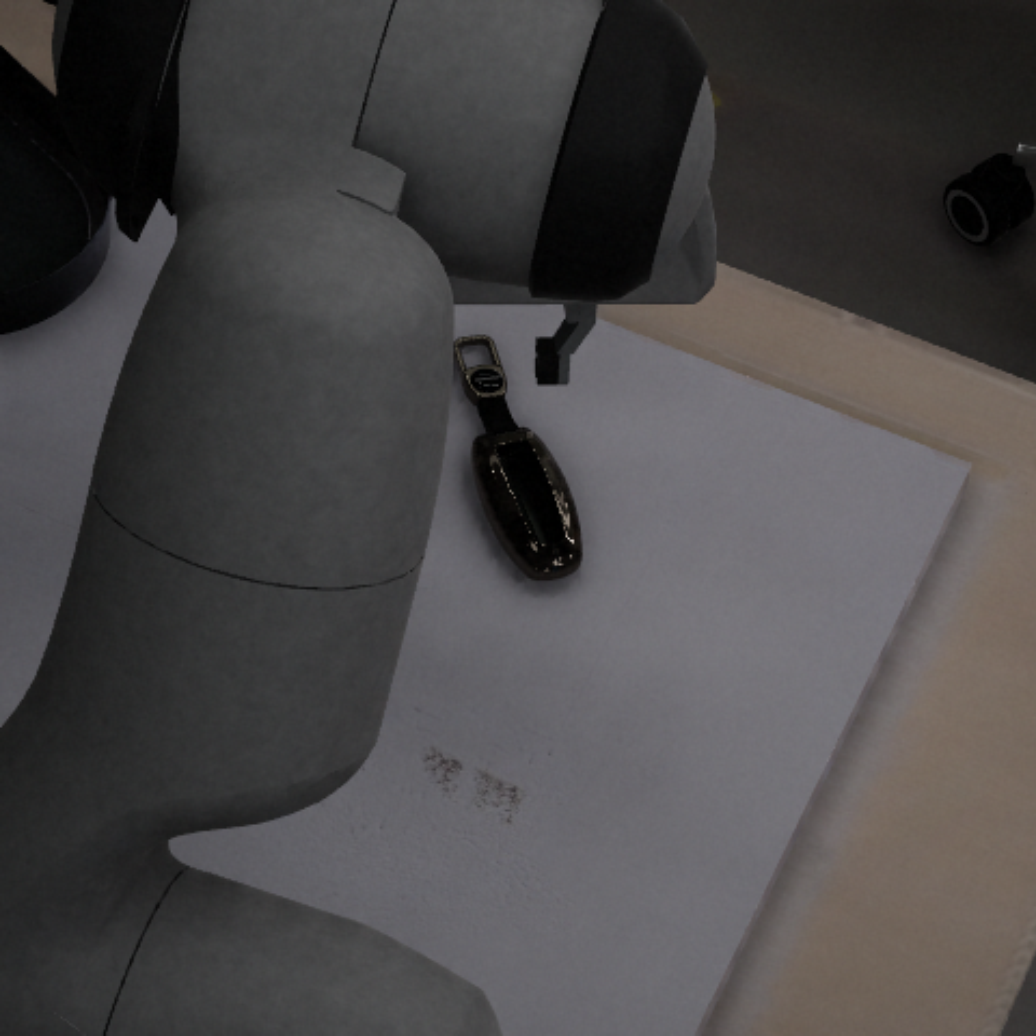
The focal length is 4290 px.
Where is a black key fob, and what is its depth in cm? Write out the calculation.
Pixel: (508, 452)
Edge pixels: (473, 477), (543, 442)
Apparent size = √((543 - 473)² + (477 - 442)²) = 78 px
Physical size ≈ 3.9 cm
Distance from the camera = focal length · physical size / apparent size = 4290 · 3.9 / 78 = 214.5 cm
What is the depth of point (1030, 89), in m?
3.239
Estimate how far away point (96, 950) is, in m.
1.410
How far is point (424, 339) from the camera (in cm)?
133.7
